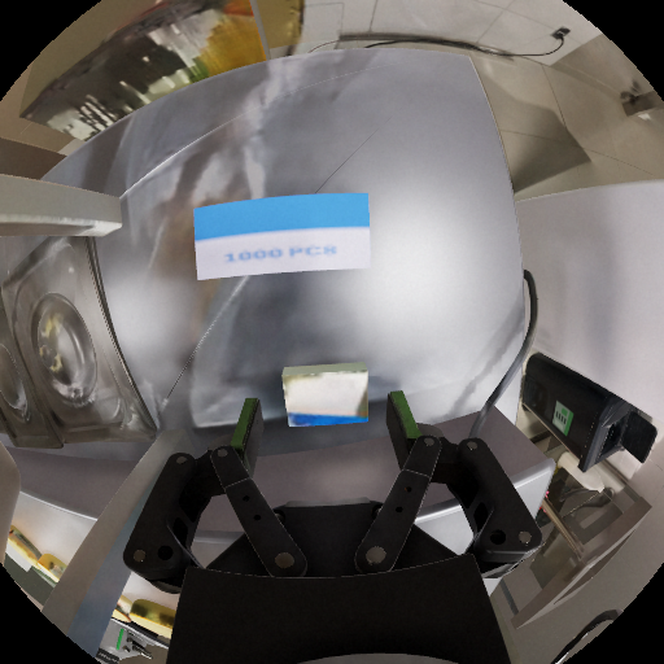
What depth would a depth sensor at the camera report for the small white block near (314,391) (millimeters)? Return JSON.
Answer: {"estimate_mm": 156}
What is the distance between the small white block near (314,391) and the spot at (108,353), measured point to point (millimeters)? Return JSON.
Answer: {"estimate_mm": 150}
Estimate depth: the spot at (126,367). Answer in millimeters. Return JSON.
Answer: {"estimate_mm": 160}
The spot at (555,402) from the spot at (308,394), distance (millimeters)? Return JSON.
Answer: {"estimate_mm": 1324}
